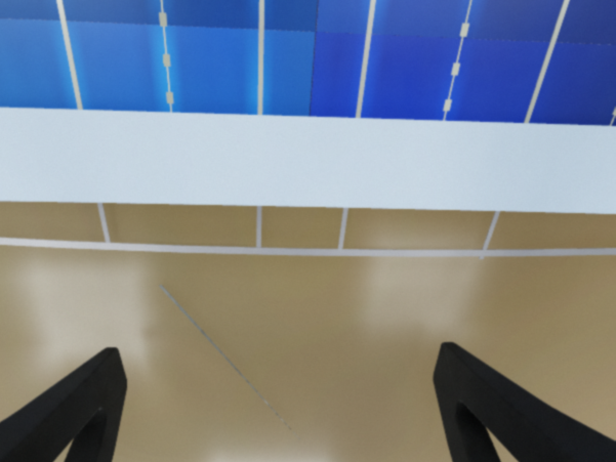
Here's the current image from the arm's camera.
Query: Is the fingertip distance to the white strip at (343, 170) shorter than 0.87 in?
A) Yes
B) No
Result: B
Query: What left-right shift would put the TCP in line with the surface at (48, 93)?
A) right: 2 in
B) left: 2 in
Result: B
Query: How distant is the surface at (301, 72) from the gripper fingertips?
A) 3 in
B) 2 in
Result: A
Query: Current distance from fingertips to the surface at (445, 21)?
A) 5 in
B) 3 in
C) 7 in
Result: B
